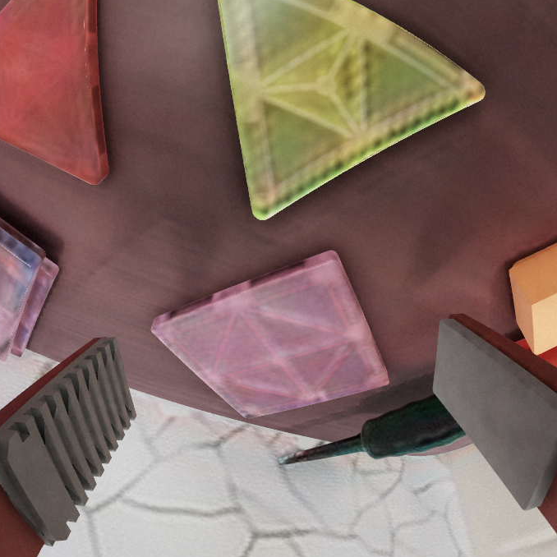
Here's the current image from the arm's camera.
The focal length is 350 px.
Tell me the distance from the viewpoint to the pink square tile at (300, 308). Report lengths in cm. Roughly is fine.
12 cm
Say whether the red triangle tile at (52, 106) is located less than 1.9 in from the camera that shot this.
no
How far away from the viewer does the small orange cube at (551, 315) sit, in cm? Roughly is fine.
9 cm
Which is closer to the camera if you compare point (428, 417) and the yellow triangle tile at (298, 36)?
the yellow triangle tile at (298, 36)
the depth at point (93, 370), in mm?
57 mm
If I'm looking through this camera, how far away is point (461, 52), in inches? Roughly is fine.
3 in
